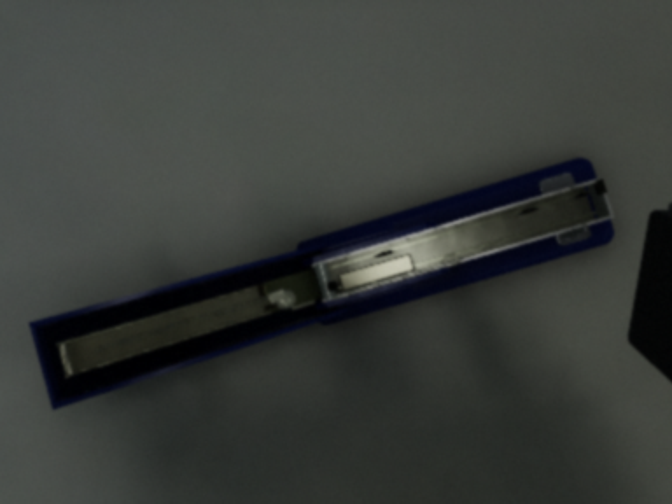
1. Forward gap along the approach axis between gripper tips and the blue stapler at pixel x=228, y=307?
12.6 cm
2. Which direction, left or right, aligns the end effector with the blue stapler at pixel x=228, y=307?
left
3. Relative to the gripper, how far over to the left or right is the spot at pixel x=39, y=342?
left by 8.5 cm
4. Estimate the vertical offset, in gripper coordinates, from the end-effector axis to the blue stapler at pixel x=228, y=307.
down by 6.1 cm
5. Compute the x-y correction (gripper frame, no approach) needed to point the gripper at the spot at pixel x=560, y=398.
right by 11.0 cm; down by 10.6 cm
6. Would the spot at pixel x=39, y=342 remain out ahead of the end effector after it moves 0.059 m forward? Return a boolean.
true
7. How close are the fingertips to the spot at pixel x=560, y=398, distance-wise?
20.7 cm
